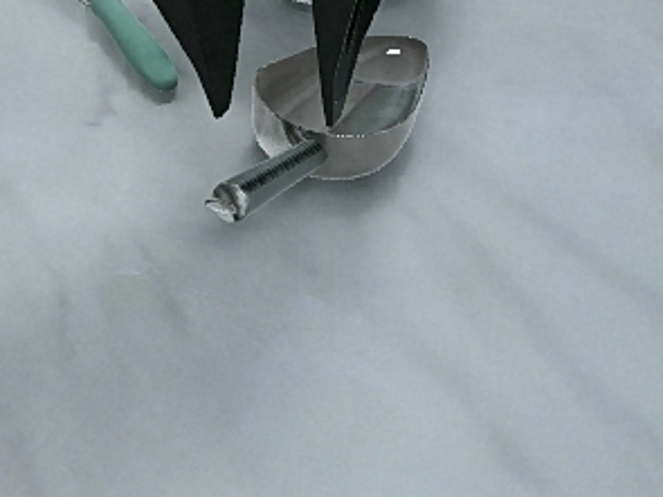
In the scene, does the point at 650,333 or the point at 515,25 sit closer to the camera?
the point at 650,333

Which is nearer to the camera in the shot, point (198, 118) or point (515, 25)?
point (198, 118)

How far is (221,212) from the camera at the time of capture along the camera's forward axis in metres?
0.519

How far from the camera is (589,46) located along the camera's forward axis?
30.33 inches

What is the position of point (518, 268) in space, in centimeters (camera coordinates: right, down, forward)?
(9.7, 1.0, 58.4)

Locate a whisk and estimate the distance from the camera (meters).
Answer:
(122, 19), 0.746 meters

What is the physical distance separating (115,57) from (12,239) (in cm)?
20.5

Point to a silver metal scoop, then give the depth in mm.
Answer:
(374, 138), 606 mm

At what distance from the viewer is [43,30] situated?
785 mm

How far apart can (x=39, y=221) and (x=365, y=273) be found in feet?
0.613

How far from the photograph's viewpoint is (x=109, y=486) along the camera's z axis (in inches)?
18.51

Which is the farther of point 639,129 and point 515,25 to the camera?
point 515,25

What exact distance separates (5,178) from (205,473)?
25.6 cm

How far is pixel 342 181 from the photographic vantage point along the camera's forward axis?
643 millimetres

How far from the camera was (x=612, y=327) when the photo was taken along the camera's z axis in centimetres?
55.1

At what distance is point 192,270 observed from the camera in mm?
579

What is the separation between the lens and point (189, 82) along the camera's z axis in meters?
0.729

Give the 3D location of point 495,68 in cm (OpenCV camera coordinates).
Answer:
(11.1, -12.3, 74.5)

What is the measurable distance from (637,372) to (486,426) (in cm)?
8.1
